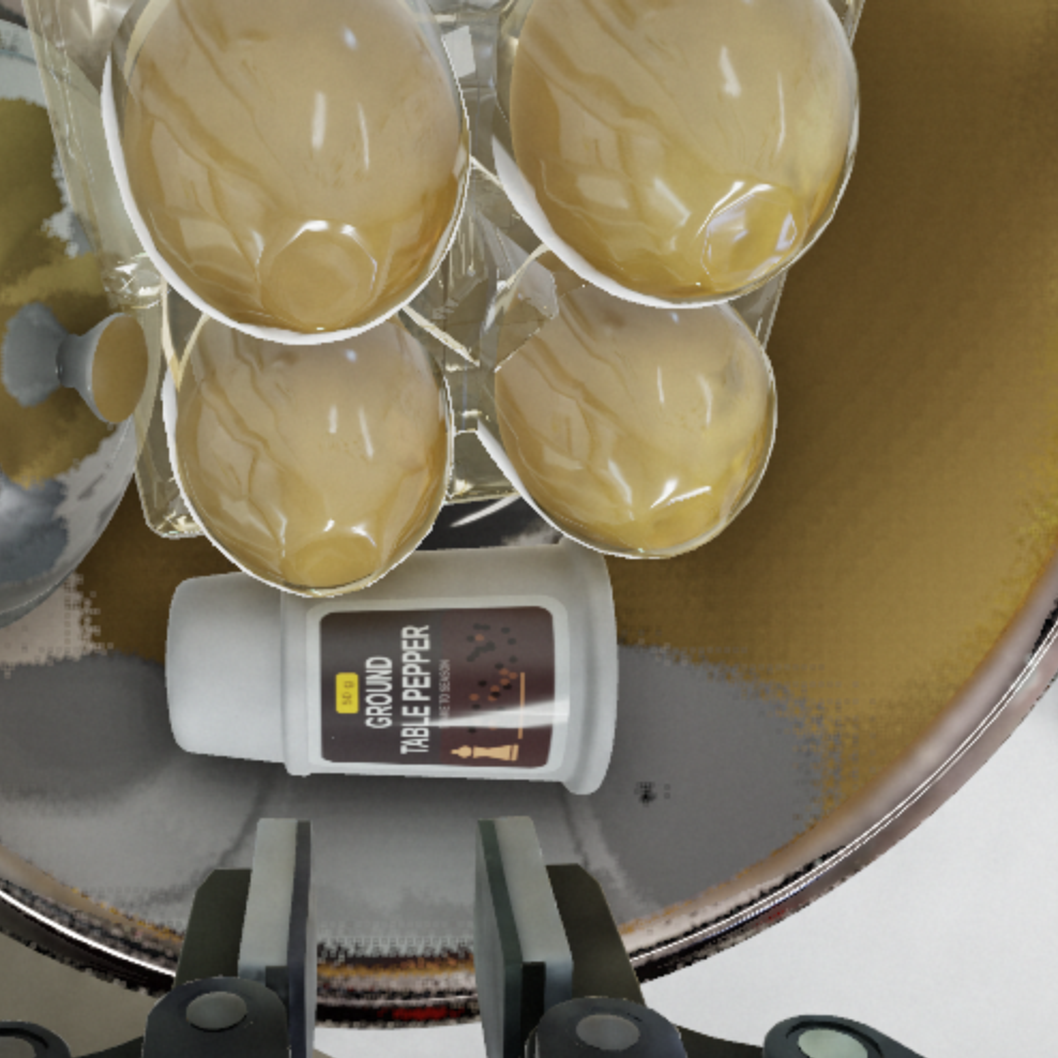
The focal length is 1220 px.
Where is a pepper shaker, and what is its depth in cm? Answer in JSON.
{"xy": [542, 639], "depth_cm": 18.8}
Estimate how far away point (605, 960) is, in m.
0.123
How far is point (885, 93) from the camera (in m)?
0.182
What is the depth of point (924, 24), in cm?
16.9
